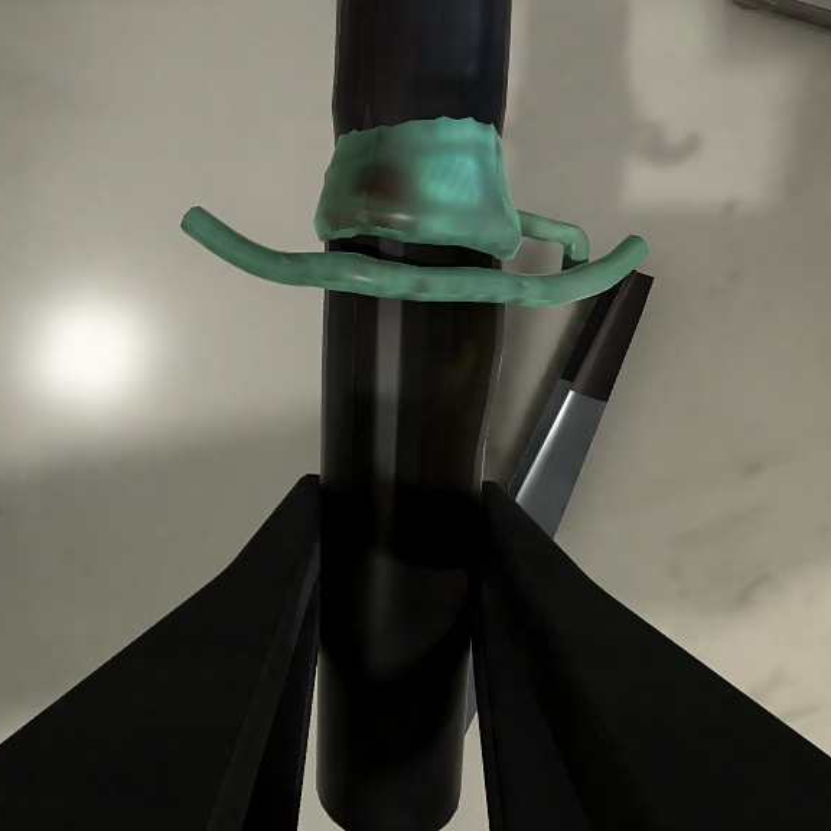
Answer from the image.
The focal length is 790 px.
Aligning the TCP with the long thin metal rod at 824,16 requires a shift to the right.
In the gripper's forward direction, the gap from the tips to the long thin metal rod at 824,16 measures 11 centimeters.
